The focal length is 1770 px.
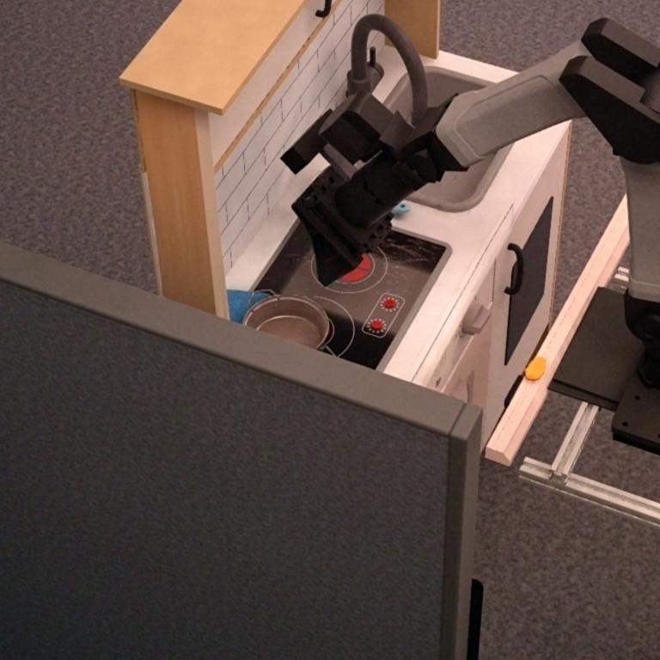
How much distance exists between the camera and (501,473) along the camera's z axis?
271.8 cm

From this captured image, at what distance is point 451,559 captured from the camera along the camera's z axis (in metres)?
1.793

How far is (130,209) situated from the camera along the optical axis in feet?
10.216

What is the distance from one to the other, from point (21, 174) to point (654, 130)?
1738 millimetres

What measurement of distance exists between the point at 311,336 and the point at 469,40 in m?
1.482

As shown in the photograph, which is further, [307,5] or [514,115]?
[307,5]

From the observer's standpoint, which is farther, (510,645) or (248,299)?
(510,645)

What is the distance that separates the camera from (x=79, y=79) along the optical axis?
3.345m

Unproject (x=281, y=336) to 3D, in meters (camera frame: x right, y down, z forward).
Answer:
(-0.056, 0.007, 2.051)

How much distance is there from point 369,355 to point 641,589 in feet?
2.492

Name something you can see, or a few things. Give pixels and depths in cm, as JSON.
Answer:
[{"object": "oven knob", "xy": [477, 318], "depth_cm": 215.1}]

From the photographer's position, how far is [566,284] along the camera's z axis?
116.98 inches

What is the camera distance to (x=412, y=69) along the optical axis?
6.986 ft

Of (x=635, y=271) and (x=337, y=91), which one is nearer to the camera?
(x=635, y=271)

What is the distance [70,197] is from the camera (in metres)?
3.137

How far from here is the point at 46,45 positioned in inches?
134.39

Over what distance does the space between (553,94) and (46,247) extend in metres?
1.518

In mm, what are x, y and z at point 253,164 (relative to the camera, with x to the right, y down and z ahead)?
(-90, -196, 2099)
